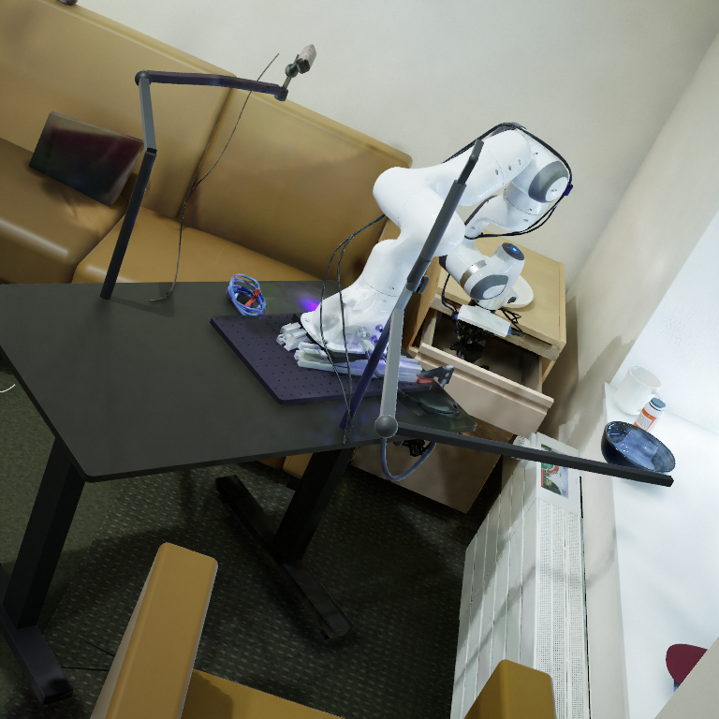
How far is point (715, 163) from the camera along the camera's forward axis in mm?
3112

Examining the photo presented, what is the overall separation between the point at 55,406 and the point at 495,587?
1.21m

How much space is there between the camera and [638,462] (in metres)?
2.88

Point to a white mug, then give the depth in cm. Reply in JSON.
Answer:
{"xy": [630, 403], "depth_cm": 306.3}

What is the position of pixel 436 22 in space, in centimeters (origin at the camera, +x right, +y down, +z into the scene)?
(23.8, -103.8, 375.3)

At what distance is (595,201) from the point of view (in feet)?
12.98

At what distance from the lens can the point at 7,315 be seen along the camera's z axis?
96.40 inches

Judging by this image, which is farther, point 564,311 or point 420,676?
point 564,311

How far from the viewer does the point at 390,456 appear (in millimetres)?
3627

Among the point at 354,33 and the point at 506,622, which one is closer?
the point at 506,622

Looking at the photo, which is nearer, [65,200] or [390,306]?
[390,306]

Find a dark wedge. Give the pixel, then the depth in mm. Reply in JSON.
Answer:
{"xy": [64, 154], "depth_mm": 3569}

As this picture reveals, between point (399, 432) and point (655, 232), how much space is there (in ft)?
5.80

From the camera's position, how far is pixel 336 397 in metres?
2.67

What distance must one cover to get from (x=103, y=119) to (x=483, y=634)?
191.3cm

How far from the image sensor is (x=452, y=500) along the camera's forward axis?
3.67m

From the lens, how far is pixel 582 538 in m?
2.85

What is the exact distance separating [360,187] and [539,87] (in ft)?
2.15

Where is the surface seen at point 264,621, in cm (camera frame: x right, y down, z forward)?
(-24.0, 66.2, 308.7)
